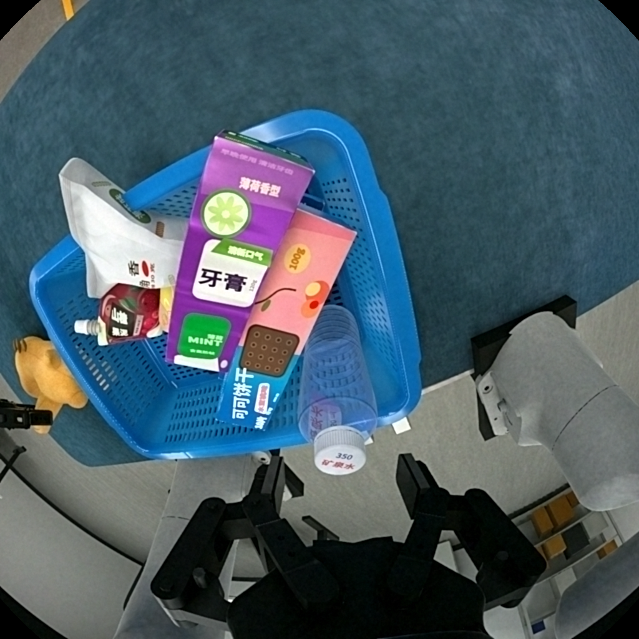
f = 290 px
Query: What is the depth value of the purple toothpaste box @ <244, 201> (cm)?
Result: ~14.4 centimetres
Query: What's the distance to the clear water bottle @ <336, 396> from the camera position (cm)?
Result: ~18.3 centimetres
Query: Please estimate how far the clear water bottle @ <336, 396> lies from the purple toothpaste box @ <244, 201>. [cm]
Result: ~12.9 centimetres
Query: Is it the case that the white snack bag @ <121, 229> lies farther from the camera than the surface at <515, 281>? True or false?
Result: False
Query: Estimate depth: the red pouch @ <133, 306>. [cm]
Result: ~22.9 centimetres
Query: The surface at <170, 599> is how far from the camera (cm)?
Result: ~5.2 centimetres
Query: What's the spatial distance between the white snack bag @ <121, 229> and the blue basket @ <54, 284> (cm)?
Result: ~15.6 centimetres
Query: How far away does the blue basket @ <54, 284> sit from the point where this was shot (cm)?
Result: ~21.7 centimetres
